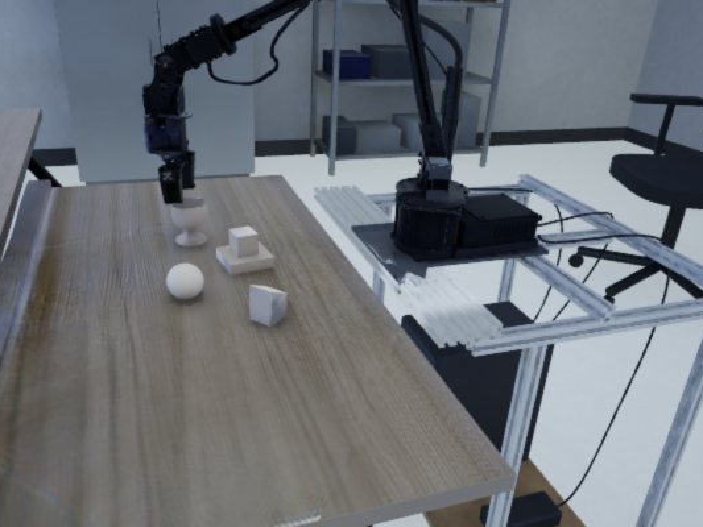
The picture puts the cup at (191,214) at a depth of 0.824 metres.
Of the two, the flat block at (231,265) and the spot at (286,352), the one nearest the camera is the spot at (286,352).
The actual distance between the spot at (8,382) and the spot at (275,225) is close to 0.456 metres.
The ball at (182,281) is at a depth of 0.692 metres.
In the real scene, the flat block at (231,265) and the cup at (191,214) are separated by 0.109 metres, point to point.
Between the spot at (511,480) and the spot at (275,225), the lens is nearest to the spot at (511,480).
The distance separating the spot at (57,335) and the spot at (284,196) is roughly 0.499 metres.
